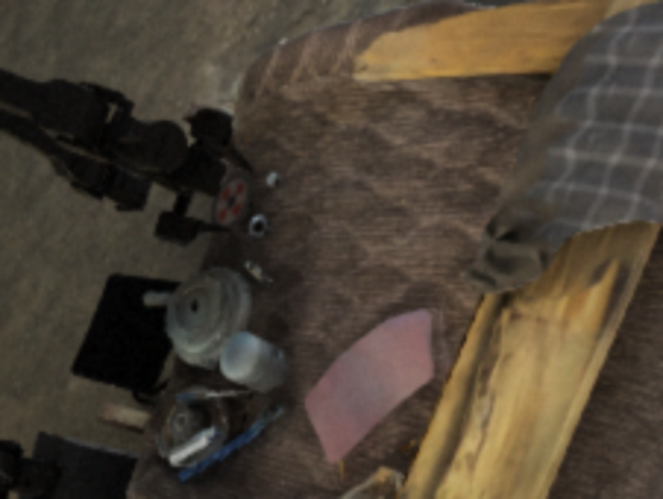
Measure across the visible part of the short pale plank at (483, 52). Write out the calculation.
True size ≈ 8.1 cm
Endpoints: (478, 11), (488, 87)
Size in the image = √((488 − 478)² + (87 − 11)²) = 77 px
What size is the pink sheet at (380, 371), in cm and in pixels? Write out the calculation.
True size ≈ 18.0 cm
Endpoints: (316, 428), (431, 327)
Size in the image = √((431 − 316)² + (428 − 327)²) = 153 px
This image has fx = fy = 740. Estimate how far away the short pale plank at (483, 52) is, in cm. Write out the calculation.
Depth = focal length × true size / size in the image = 740 × 8.1 / 77 = 77.8 cm
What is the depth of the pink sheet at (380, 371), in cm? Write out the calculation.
Depth = focal length × true size / size in the image = 740 × 18.0 / 153 = 87.1 cm
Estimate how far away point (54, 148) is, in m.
1.114
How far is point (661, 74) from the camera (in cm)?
61.8
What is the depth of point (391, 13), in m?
0.971
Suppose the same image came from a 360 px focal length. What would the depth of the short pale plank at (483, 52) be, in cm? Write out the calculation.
Depth = focal length × true size / size in the image = 360 × 8.1 / 77 = 37.9 cm
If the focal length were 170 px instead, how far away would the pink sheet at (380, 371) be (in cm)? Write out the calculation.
Depth = focal length × true size / size in the image = 170 × 18.0 / 153 = 20.0 cm
